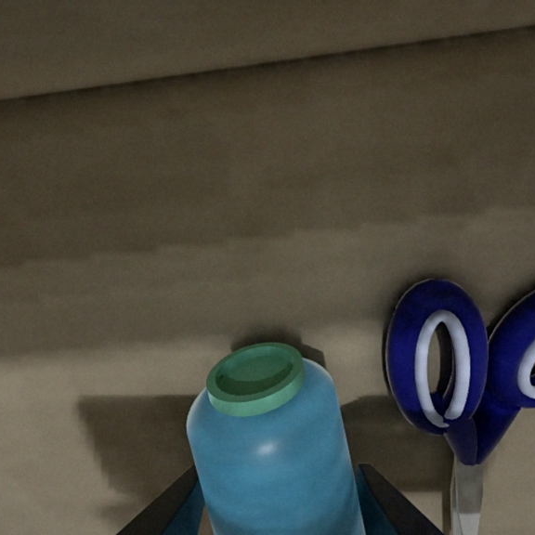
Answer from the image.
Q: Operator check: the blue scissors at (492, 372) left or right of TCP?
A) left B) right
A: B
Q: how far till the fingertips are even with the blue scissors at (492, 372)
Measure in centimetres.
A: 1.9 centimetres
